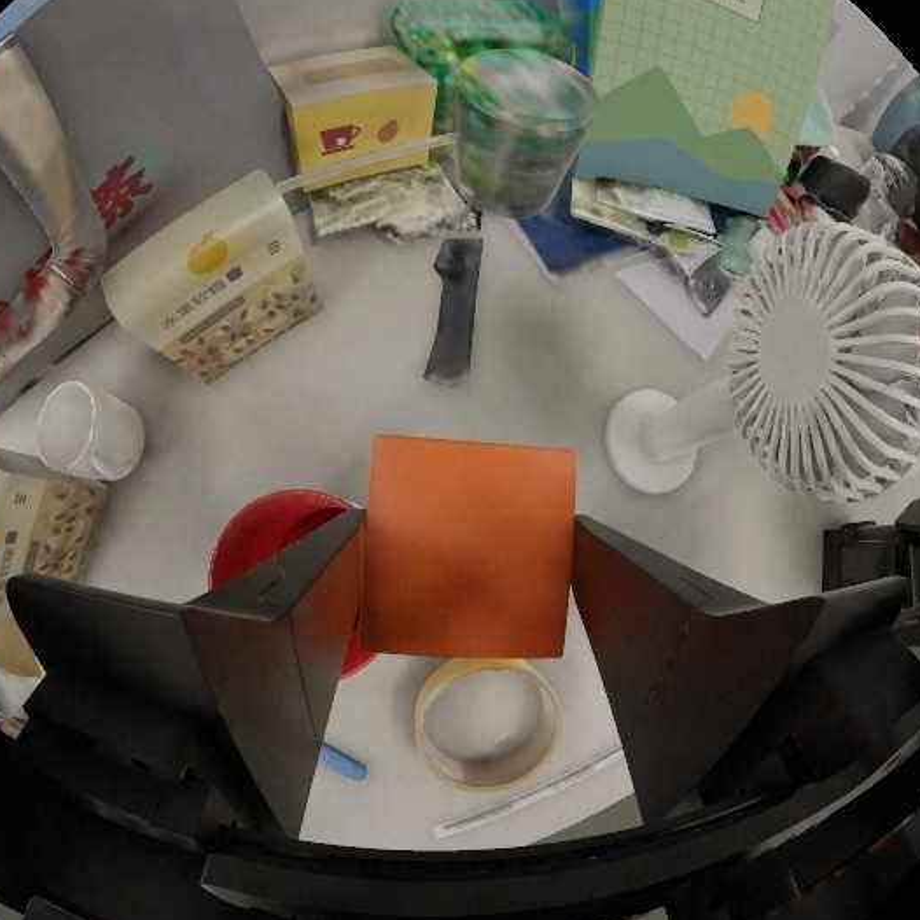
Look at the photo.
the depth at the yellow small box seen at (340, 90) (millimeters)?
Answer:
It's roughly 191 mm from the lens.
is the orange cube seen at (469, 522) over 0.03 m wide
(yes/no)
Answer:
Yes
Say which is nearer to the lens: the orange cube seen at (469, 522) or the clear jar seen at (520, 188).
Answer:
The orange cube.
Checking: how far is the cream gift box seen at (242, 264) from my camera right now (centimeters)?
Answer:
About 18.7 cm from the camera.
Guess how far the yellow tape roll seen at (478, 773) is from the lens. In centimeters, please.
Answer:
About 22.7 cm from the camera.
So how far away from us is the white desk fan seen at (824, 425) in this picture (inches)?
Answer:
The white desk fan seen at (824, 425) sits about 3.9 in away.
